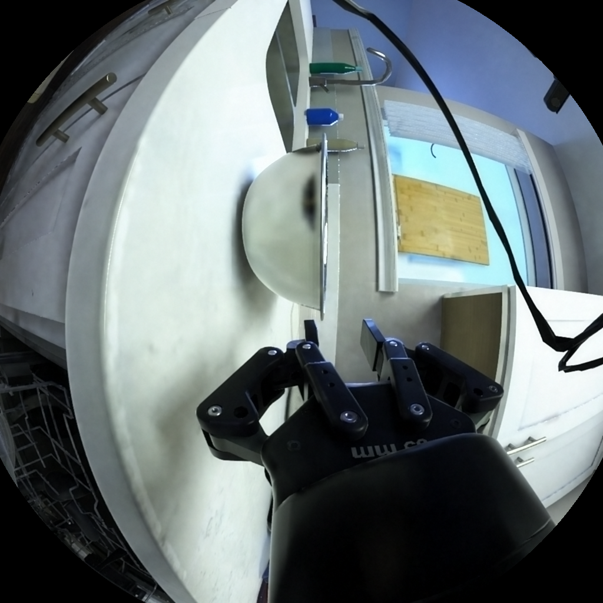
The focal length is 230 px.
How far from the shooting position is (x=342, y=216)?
2.347 ft

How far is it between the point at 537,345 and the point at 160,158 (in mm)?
652

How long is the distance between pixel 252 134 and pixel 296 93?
769 millimetres

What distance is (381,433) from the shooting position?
2.71 inches

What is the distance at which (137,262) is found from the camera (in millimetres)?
85

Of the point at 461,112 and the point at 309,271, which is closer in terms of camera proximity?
the point at 309,271

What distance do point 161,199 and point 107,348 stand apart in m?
0.075

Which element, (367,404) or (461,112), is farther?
(461,112)

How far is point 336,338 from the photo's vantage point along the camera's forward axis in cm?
70.0

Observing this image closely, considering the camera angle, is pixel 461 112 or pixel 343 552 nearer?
pixel 343 552

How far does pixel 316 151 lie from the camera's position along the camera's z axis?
165mm

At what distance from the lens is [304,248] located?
0.168m

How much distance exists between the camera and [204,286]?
14.9cm

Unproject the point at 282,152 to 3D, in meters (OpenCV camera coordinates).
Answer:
(-0.033, -0.257, 0.346)

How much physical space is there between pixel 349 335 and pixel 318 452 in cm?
65.1

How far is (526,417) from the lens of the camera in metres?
0.308

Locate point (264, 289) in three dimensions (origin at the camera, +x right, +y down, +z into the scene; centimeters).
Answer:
(-4.8, -1.6, 29.8)
